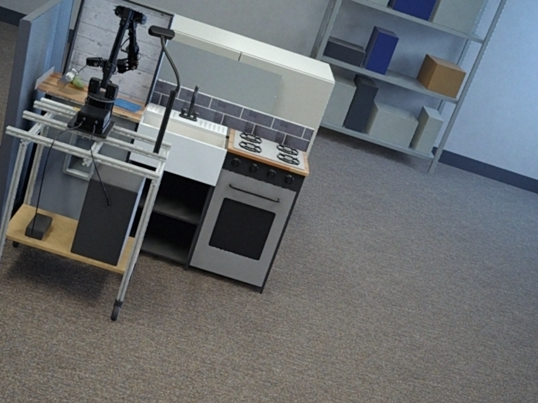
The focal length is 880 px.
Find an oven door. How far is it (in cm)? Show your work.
Pixel: (235, 208)
Edges: (205, 215), (278, 240)
Size in the image = √((278 − 205)² + (240 − 215)²) = 77 px
Actual size ≈ 29.2 cm
Depth = focal length × actual size ÷ size in the image = 880 × 29.2 ÷ 77 = 333.7 cm
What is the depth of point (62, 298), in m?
2.922
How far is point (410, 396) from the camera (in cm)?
304.2
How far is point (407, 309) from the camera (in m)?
3.749
